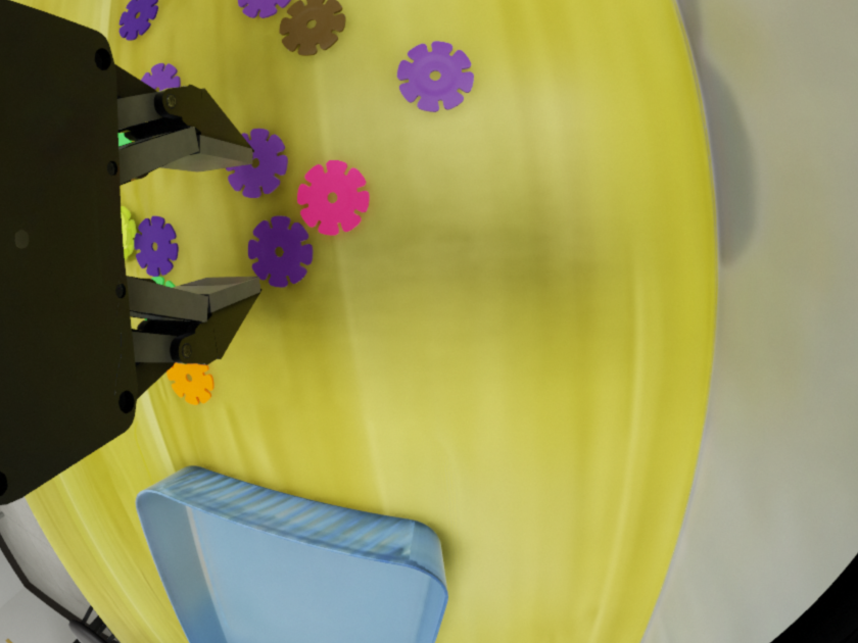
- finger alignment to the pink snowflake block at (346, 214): 44 millimeters right and 2 millimeters up
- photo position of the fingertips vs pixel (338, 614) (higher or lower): higher
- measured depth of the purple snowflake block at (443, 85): 161 millimeters
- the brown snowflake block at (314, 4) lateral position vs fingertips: 26 millimeters right
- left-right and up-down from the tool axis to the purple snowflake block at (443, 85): 85 millimeters right and 57 millimeters up
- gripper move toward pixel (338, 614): 23 millimeters right, 263 millimeters down and 25 millimeters forward
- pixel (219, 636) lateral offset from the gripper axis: 94 millimeters left
